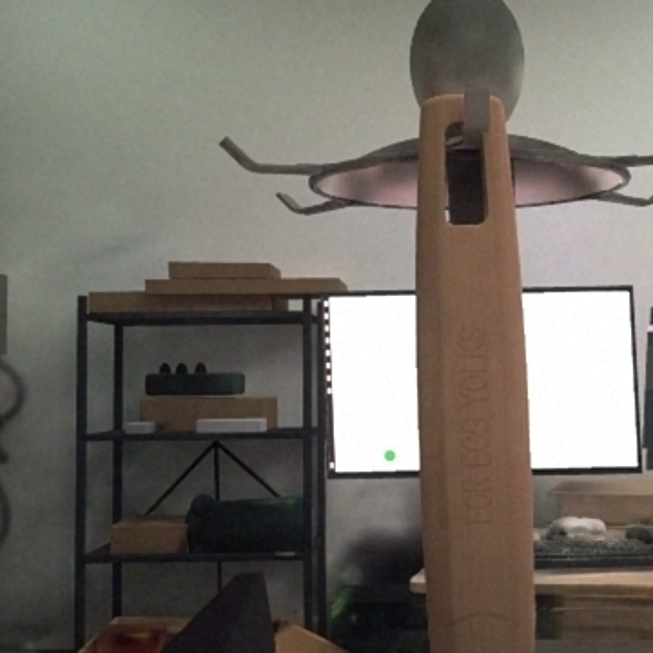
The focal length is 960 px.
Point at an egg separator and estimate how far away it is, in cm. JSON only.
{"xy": [463, 575], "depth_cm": 18.9}
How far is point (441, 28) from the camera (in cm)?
24.2
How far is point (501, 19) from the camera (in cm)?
24.4
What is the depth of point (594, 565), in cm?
169.7
